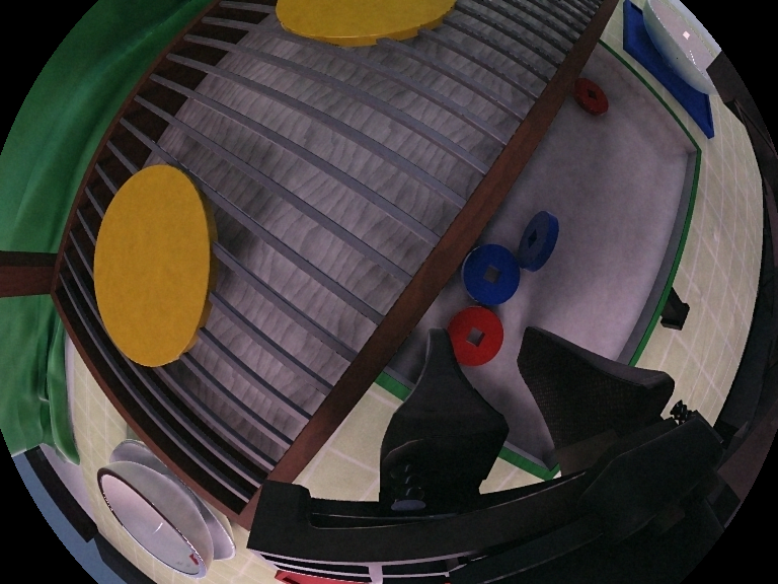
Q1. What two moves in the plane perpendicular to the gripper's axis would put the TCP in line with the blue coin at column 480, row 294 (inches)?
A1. right: 0.1 inches / up: 0.7 inches

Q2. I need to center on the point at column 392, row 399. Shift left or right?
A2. left

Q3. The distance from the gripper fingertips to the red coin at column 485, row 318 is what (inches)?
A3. 0.6 inches

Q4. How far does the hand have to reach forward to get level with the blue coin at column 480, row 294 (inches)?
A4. 0.7 inches

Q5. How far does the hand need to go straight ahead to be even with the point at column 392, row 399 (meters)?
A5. 0.012 meters

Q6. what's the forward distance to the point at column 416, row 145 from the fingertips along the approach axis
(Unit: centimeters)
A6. 1.6 centimeters

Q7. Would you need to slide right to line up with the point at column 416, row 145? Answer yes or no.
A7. no

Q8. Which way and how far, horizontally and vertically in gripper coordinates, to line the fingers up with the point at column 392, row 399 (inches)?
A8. left: 1.6 inches / down: 1.7 inches

